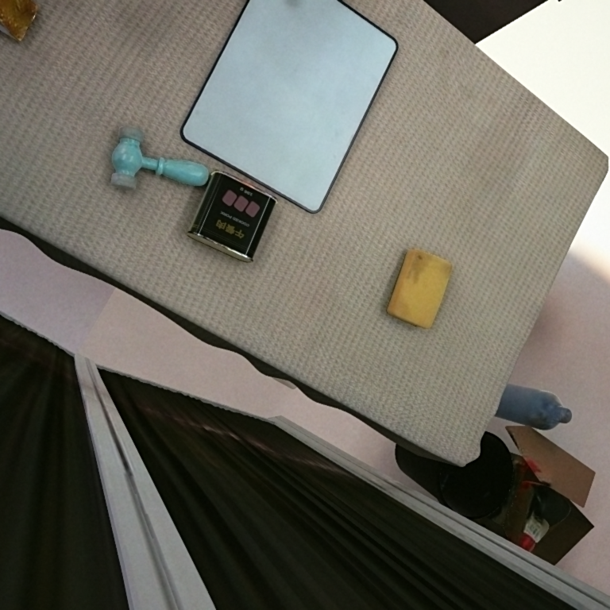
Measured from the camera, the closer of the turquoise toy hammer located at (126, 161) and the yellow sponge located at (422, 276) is the turquoise toy hammer.
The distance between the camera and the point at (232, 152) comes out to 91.1 cm.
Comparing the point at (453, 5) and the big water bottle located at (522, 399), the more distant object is the big water bottle located at (522, 399).
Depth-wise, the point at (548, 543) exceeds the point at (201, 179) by 85.0 cm.
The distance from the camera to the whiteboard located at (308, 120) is 94.8 cm.
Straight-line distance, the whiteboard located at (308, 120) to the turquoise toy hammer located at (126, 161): 27.1 cm.
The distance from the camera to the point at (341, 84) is 96.4 cm.
